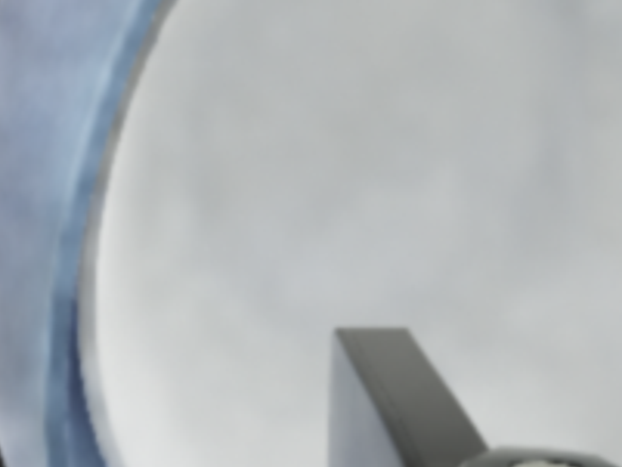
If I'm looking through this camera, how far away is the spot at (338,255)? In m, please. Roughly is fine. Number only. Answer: 0.26
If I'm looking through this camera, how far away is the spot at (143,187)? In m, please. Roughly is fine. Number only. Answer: 0.23
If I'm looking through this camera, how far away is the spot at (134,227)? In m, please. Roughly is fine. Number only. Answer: 0.23
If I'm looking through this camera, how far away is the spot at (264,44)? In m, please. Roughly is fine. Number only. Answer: 0.24
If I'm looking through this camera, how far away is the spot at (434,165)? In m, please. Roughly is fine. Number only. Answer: 0.27
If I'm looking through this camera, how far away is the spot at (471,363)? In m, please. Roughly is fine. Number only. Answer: 0.28
